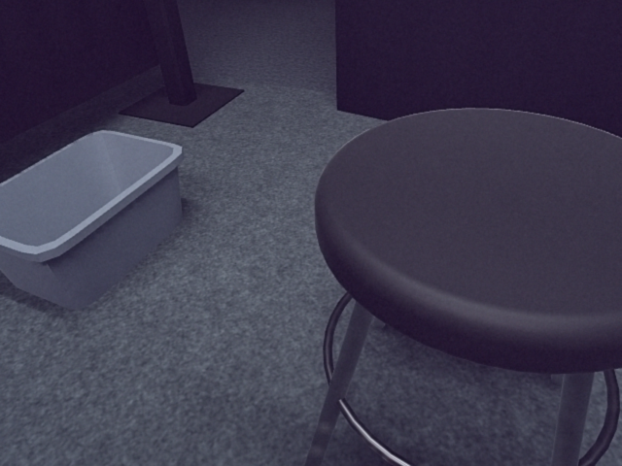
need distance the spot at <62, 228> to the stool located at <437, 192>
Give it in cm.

95.4cm.

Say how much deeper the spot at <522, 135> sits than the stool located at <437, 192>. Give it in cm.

7.5cm.

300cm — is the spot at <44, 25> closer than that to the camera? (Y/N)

Y.

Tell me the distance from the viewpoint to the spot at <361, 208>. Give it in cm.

39.7cm.

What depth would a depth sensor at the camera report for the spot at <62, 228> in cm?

107.1cm.

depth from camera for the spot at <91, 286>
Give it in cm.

90.0cm.

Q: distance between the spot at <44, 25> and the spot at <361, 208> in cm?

121.8cm.

